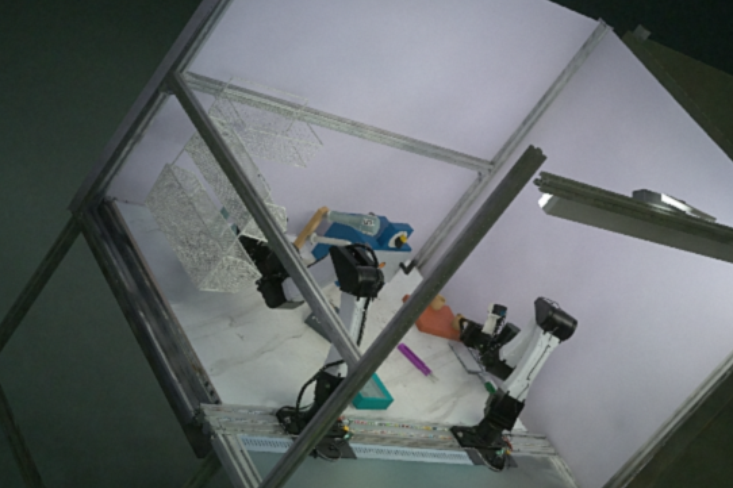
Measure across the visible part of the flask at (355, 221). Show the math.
Real size ≈ 13.7 cm
Endpoints: (330, 215), (379, 227)
Size in the image = sqrt((379 - 330)^2 + (227 - 215)^2) = 50 px
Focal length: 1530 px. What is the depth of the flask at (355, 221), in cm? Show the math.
Distance = focal length * real size / size in the image = 1530 * 13.7 / 50 = 419.2 cm
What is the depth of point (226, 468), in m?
3.318
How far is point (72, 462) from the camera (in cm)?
419.5
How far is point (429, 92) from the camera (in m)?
4.189
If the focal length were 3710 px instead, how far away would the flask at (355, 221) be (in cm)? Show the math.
Distance = focal length * real size / size in the image = 3710 * 13.7 / 50 = 1016.5 cm
